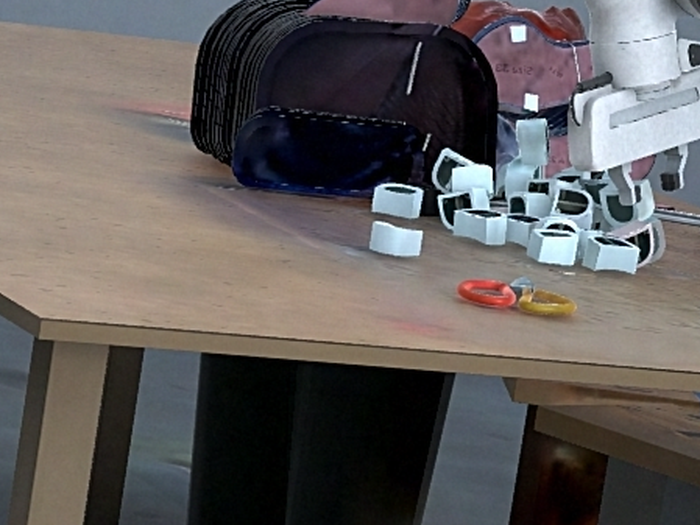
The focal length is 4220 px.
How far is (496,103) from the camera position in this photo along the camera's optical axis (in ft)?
15.060

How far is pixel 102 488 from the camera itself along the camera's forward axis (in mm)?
6033

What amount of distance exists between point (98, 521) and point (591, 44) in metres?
1.955

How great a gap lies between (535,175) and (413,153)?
0.160m

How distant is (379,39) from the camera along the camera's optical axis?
4.538 meters

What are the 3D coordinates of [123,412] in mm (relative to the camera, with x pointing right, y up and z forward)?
(-323, -214, 6024)

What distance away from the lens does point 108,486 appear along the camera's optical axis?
6036mm

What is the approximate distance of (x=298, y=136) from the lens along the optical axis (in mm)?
4491

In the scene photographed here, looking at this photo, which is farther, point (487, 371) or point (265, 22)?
point (265, 22)

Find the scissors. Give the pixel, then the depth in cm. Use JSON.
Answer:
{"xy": [509, 299], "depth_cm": 387.6}

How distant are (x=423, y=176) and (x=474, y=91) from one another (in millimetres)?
114

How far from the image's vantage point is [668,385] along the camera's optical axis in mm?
3668

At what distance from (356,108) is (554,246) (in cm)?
39.6

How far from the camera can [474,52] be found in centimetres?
457.4

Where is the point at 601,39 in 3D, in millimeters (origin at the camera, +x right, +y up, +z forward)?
(253, 224, 4258)

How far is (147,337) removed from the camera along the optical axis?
3.466m
